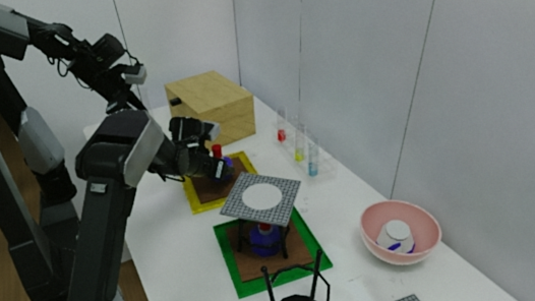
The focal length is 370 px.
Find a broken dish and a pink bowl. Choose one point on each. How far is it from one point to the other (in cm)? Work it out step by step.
Broken dish: at (396, 234), depth ≈ 72.0 cm
Pink bowl: at (421, 222), depth ≈ 75.4 cm
Gap across the image ≈ 6.8 cm
Depth gap = 75.4 - 72.0 = 3.4 cm
Distance = sqrt(gap across the image^2 + depth gap^2) = sqrt(6.8^2 + 3.4^2) = 7.6 cm
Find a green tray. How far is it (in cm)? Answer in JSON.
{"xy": [223, 238], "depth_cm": 81.1}
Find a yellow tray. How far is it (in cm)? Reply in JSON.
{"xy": [216, 203], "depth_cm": 90.3}
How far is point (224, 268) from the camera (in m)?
0.750
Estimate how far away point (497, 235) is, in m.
0.656
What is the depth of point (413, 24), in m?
0.665
